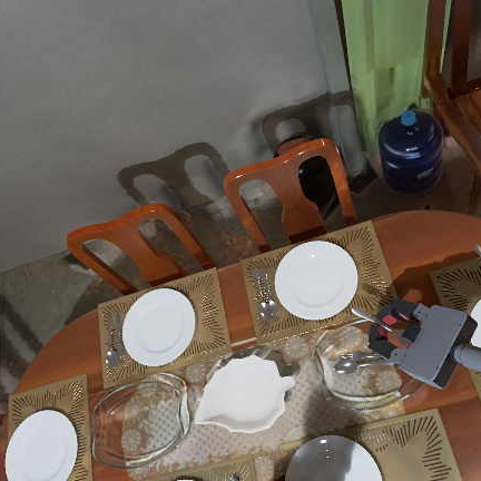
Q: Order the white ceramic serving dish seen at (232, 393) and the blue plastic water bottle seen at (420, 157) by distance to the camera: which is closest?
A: the white ceramic serving dish
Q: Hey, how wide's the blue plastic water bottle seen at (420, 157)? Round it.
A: approx. 0.3 m
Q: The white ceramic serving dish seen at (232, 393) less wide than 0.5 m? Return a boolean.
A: true
